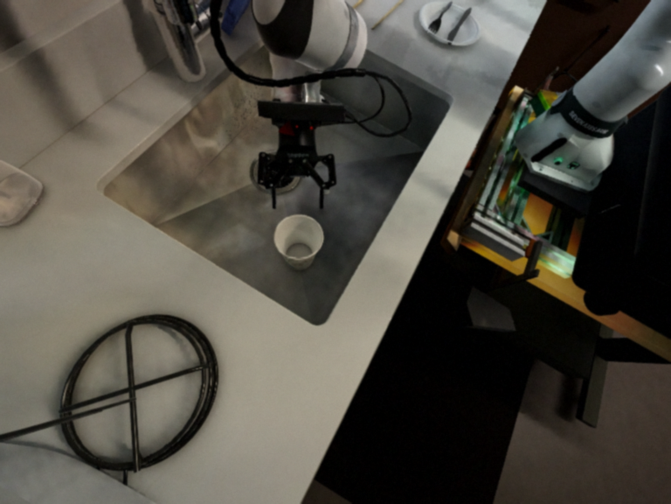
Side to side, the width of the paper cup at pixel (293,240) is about 8.9 cm.
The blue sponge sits 50.7 cm from the camera.
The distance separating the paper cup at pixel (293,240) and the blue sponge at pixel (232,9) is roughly 44.5 cm.
